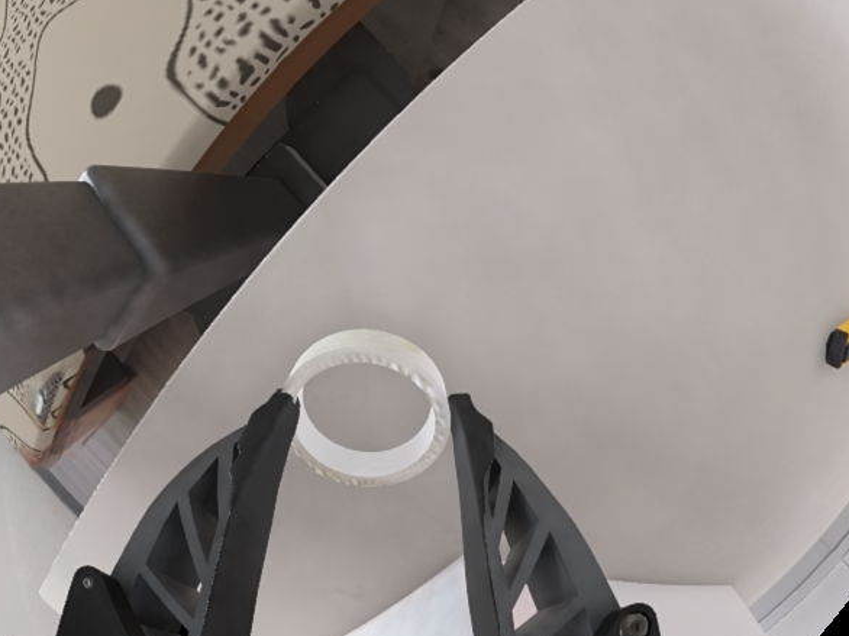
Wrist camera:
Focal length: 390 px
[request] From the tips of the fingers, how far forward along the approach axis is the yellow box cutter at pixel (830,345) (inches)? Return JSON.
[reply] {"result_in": 0.9}
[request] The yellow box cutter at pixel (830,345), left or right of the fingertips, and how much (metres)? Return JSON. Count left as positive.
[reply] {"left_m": -0.293}
